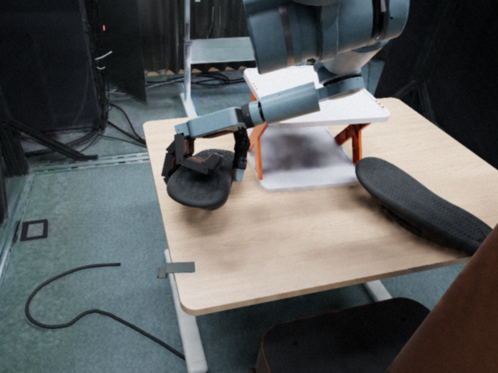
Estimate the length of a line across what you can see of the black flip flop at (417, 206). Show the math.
Real span ≈ 9.5 cm
Edge pixels: (404, 228), (429, 189)
Span in the image = √((429 - 404)² + (228 - 189)²) = 46 px
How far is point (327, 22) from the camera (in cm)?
31.9
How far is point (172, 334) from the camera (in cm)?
117.5
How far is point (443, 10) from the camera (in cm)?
172.1
